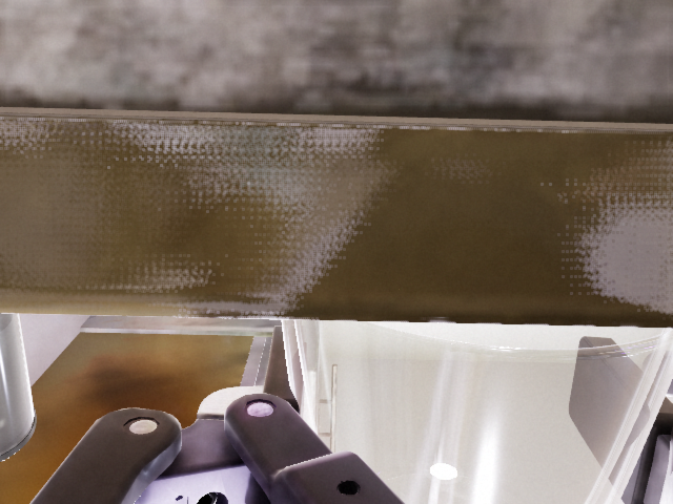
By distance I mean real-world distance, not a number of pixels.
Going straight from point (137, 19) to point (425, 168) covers 32 mm.
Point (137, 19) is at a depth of 68 mm.
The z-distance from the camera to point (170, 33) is 68 mm.
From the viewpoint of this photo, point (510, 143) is 64 mm away.
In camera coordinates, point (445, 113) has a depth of 71 mm.
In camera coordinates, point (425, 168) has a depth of 65 mm.
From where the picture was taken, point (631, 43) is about 68 mm away.
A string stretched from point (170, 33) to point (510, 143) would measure 35 mm.
